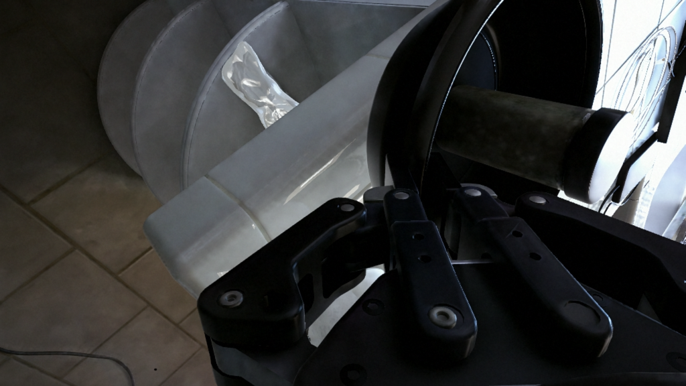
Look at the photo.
how far is the plastic packet at (260, 92) from the point at (680, 292) in real life
Answer:
approx. 0.515 metres
how far is the point at (307, 350) from the point at (293, 339) in real life
Answer:
approx. 0.004 metres
how far is the point at (421, 118) from the point at (70, 13) in real life
Answer:
approx. 1.028 metres
how far is the point at (8, 52) from the point at (173, 376) in real life
Answer:
approx. 1.121 metres
Would you say the plastic packet at (260, 92) sits under 0.9 metres away from the camera? (Y/N)
Answer:
Y
